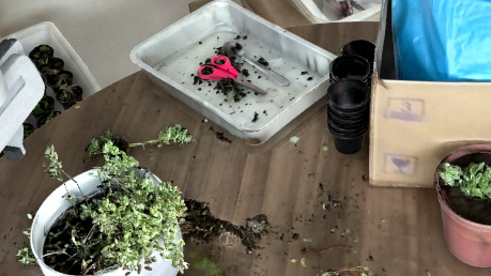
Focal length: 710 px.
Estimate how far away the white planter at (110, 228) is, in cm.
84.3
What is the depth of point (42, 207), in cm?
87.3
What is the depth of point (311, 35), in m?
1.257
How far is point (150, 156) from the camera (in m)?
1.058
